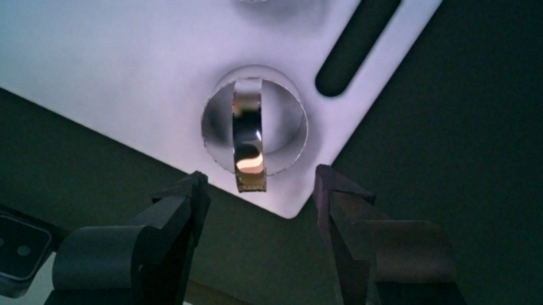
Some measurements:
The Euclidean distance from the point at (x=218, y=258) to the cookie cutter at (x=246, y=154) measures 6.4 inches.
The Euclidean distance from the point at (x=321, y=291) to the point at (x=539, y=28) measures 10.0 inches.
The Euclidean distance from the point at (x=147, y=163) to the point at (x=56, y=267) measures 8.0 inches.
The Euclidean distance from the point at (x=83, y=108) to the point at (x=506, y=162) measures 11.9 inches.
